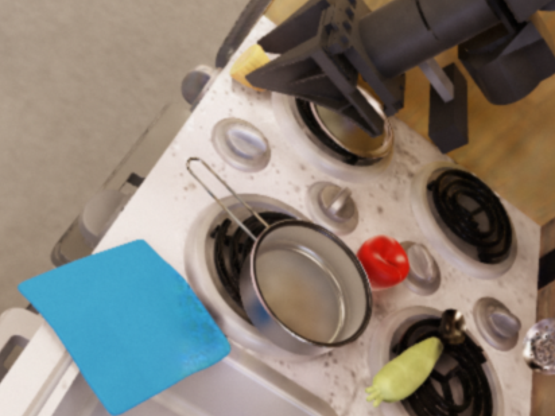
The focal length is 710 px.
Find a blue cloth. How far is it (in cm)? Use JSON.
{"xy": [117, 299], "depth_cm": 44.6}
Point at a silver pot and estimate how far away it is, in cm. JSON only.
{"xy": [297, 288], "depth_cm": 51.9}
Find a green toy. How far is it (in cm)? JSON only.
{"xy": [420, 354], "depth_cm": 53.9}
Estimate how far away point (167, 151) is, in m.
0.54
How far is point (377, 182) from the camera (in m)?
0.68
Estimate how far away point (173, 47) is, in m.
1.52
